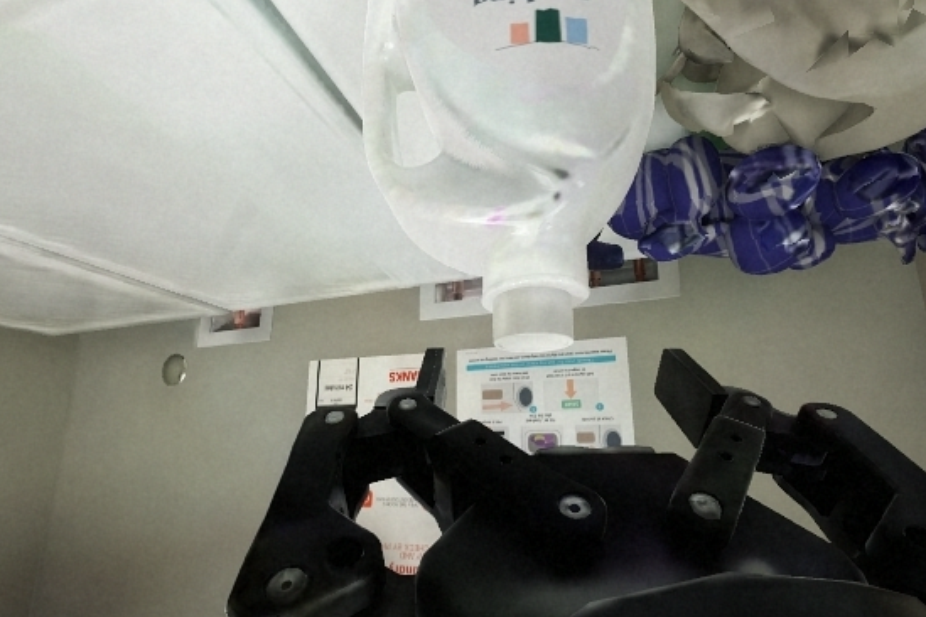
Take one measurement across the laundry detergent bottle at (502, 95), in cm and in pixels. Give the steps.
True span ≈ 17.9 cm
Edges: (363, 95), (654, 95)
Span in the image = 654 - 363 = 291 px
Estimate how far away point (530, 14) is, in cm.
21.4
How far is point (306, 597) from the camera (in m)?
0.06
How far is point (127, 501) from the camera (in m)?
1.22
